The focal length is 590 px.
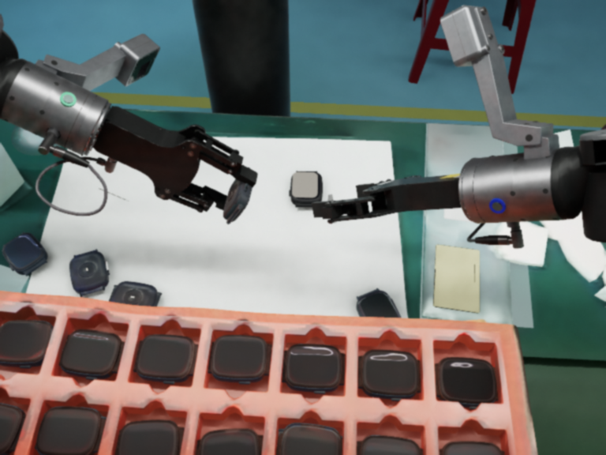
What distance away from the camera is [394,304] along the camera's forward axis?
67.7cm

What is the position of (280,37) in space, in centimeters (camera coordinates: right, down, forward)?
(-3.1, -26.1, 80.6)

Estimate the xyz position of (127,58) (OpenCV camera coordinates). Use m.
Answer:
(-0.181, -0.175, 0.606)

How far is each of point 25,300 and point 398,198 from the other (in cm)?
35.6

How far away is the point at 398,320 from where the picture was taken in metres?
0.533

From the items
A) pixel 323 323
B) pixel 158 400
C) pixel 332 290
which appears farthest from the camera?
pixel 332 290

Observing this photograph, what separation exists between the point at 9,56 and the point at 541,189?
1.525 ft

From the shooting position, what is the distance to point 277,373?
20.25 inches

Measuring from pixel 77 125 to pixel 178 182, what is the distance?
4.26 inches

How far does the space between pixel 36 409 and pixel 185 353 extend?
0.129 m

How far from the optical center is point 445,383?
0.504 meters

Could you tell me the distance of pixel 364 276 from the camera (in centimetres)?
70.7

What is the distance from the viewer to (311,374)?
51.6cm

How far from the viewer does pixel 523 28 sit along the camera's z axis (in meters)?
1.700

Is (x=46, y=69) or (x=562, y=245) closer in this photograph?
(x=46, y=69)

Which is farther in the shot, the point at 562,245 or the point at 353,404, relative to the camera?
the point at 562,245

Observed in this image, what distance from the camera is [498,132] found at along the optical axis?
18.68 inches

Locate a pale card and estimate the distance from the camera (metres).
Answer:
(454,287), 0.696 metres
